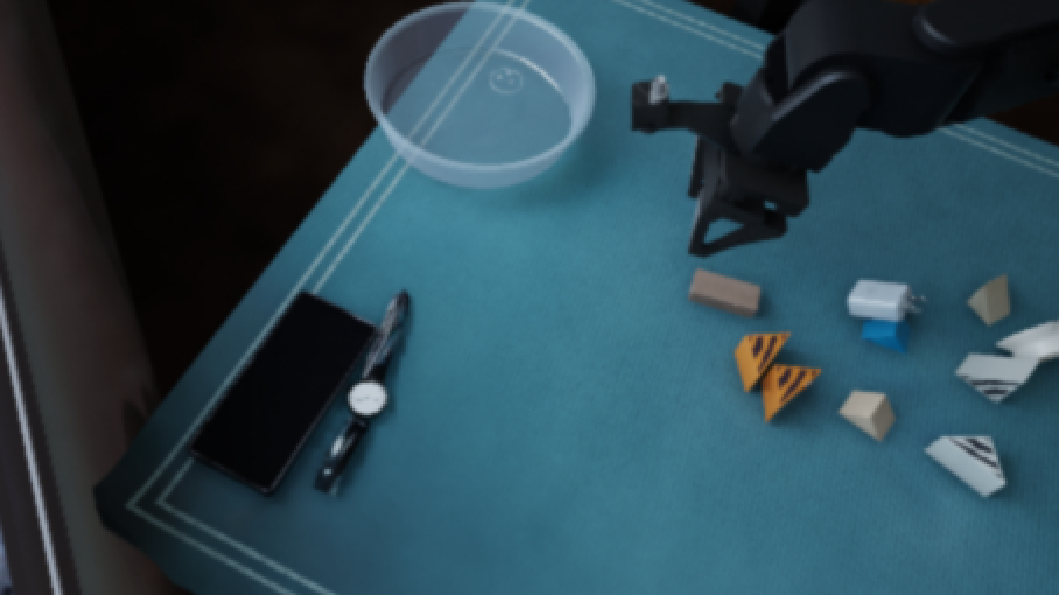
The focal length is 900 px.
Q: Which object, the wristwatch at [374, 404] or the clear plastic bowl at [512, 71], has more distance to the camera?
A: clear plastic bowl
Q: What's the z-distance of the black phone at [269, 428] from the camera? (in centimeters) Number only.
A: 71.5
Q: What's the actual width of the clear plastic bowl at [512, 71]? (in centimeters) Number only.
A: 21.6
